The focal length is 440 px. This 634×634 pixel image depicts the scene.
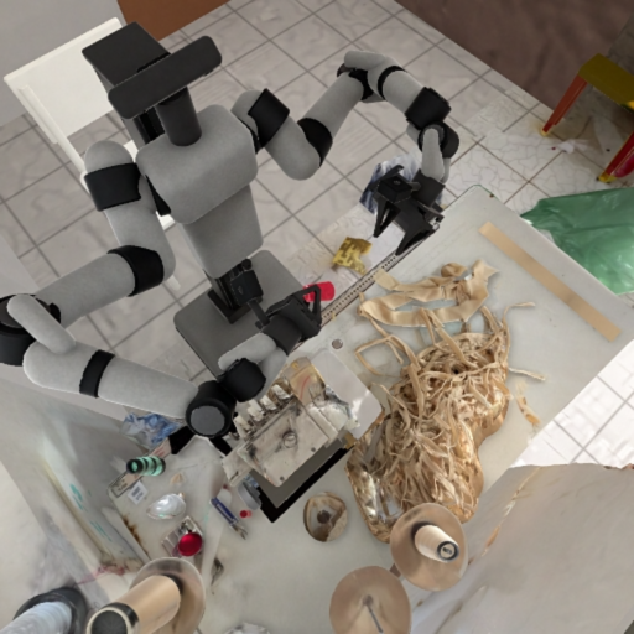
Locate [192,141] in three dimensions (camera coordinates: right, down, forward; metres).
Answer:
(-0.212, -0.299, 0.758)

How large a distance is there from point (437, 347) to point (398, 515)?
14.75 inches

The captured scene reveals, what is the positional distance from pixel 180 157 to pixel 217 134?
7.7 centimetres

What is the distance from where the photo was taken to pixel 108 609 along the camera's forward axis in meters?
0.522

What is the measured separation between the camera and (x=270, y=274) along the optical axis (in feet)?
5.687

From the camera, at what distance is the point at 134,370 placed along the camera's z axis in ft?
1.976

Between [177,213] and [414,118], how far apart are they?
450mm

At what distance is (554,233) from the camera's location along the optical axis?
1.978 m

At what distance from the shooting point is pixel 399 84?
0.831 metres

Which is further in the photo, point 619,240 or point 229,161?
point 619,240

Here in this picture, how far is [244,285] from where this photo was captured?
0.651 meters

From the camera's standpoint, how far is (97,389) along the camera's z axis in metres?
0.590

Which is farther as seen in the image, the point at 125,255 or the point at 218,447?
the point at 218,447

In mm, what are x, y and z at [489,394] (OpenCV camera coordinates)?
(363, 162, 934)

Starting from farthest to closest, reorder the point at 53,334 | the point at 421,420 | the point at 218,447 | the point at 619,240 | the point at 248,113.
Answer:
the point at 619,240
the point at 218,447
the point at 421,420
the point at 248,113
the point at 53,334

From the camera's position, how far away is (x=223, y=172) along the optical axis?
798 mm

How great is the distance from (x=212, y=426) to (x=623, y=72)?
7.322 feet

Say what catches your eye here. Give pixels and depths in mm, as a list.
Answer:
- yellow checked cloth (351, 256): 1936 mm
- beige thread cone (146, 601): 577 mm
- cream thread cone (425, 536): 675 mm
